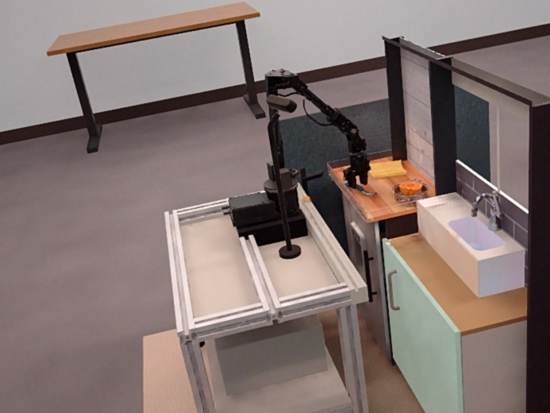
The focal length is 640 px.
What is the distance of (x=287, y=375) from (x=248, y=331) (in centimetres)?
15.4

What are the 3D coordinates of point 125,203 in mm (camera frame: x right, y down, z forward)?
(-796, -15, 3435)

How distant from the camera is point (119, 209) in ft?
11.088

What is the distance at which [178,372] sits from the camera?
6.838 feet

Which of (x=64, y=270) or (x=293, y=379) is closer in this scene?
(x=293, y=379)

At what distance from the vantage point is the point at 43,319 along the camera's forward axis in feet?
8.201

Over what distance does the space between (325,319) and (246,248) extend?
641 mm

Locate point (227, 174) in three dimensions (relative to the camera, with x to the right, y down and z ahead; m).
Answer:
(-0.266, -0.180, 3.600)

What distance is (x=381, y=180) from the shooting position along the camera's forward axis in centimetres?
193.8

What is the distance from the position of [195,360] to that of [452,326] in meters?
0.569

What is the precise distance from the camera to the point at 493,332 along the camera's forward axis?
138.2 centimetres

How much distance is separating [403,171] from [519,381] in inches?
28.38

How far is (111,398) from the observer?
2018 millimetres

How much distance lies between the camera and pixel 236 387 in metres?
1.652

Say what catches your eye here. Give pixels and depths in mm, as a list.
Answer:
- yellow folded cloth [375,172]: 1976 mm
- cupboard door [437,346]: 1500 mm

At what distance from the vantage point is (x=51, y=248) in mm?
3065

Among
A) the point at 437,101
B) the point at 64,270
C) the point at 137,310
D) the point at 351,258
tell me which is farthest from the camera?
the point at 64,270

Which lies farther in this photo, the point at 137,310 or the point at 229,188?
the point at 229,188
